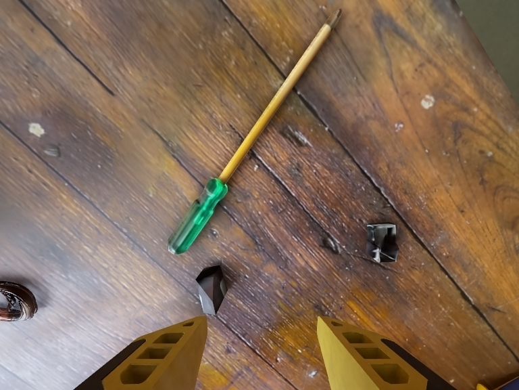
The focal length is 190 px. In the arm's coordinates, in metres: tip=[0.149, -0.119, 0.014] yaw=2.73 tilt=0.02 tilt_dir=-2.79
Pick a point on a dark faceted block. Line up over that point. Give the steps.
Dark faceted block: pixel (209, 290)
Spot straight below the gripper: (260, 270)
Offset right in the image: about -0.042 m
Offset up in the image: about -0.003 m
Image right, in the arm's axes = (cos(yaw), sin(yaw)) = (cos(2.73), sin(2.73)) = (-0.916, 0.400)
Image up, in the arm's axes = (-sin(yaw), cos(yaw)) = (-0.400, -0.916)
Move = offset right * image right + offset up * image up = -0.042 * (-0.916, 0.400) + (-0.003) * (-0.400, -0.916) = (0.040, -0.014) m
New position = tip + move = (0.149, -0.119) + (0.040, -0.014) = (0.189, -0.133) m
Length of the move = sqrt(0.040^2 + (-0.014)^2) = 0.042 m
Already lined up (within 0.02 m)? 0.042 >= 0.02, so no
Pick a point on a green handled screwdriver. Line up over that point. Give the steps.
Green handled screwdriver: pixel (183, 233)
Spot straight below the gripper: (260, 270)
Offset right in the image: about -0.063 m
Offset up in the image: about 0.044 m
Image right, in the arm's axes = (cos(yaw), sin(yaw)) = (cos(2.73), sin(2.73)) = (-0.916, 0.400)
Image up, in the arm's axes = (-sin(yaw), cos(yaw)) = (-0.400, -0.916)
Move = offset right * image right + offset up * image up = -0.063 * (-0.916, 0.400) + 0.044 * (-0.400, -0.916) = (0.040, -0.066) m
New position = tip + move = (0.149, -0.119) + (0.040, -0.066) = (0.189, -0.185) m
Length of the move = sqrt(0.040^2 + (-0.066)^2) = 0.077 m
Already lined up (within 0.02 m)? 0.077 >= 0.02, so no
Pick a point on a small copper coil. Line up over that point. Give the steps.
Small copper coil: pixel (13, 288)
Spot straight below the gripper: (260, 270)
Offset right in the image: about -0.219 m
Offset up in the image: about -0.009 m
Image right, in the arm's axes = (cos(yaw), sin(yaw)) = (cos(2.73), sin(2.73)) = (-0.916, 0.400)
Image up, in the arm's axes = (-sin(yaw), cos(yaw)) = (-0.400, -0.916)
Move = offset right * image right + offset up * image up = -0.219 * (-0.916, 0.400) + (-0.009) * (-0.400, -0.916) = (0.204, -0.079) m
New position = tip + move = (0.149, -0.119) + (0.204, -0.079) = (0.353, -0.198) m
Length of the move = sqrt(0.204^2 + (-0.079)^2) = 0.219 m
Already lined up (within 0.02 m)? 0.219 >= 0.02, so no
